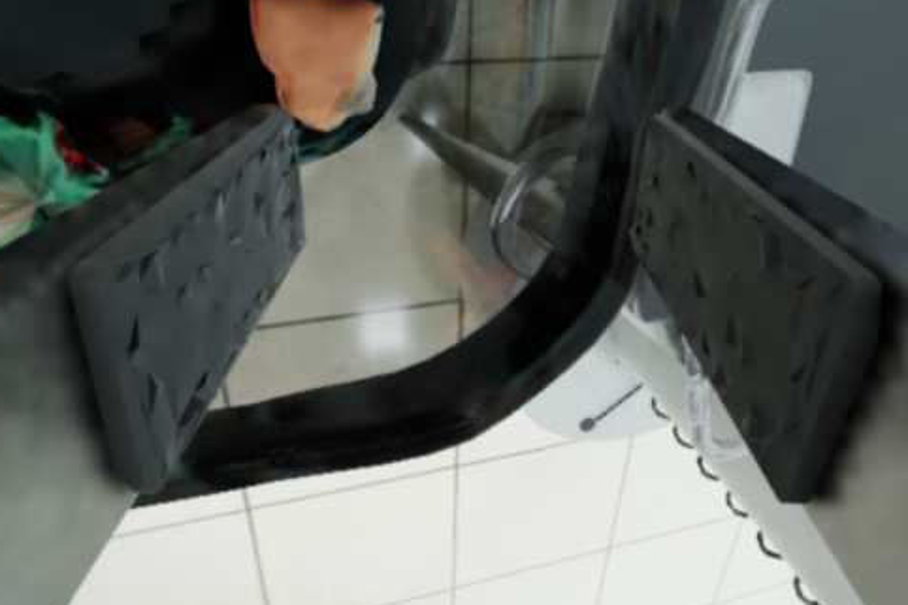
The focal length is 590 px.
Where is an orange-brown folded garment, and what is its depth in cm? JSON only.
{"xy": [321, 78], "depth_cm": 30.1}
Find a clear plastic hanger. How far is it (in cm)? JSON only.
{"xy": [748, 112], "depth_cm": 27.4}
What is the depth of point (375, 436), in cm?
18.9
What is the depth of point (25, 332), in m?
0.038
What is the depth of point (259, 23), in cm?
29.0
